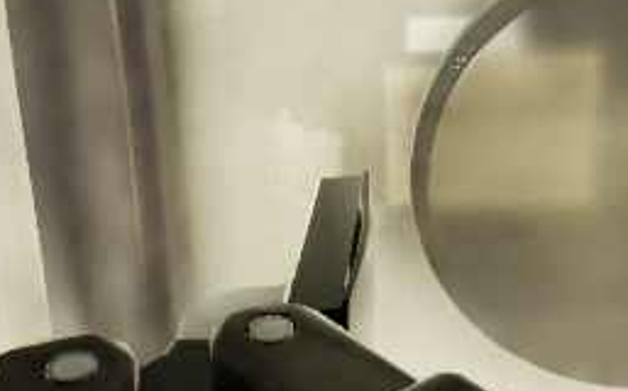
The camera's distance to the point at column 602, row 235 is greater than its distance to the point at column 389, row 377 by 0.06 m.
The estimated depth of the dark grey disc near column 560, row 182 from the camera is 0.16 m.
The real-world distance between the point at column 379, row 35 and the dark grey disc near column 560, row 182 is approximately 0.03 m.
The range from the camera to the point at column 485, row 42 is 0.16 m.
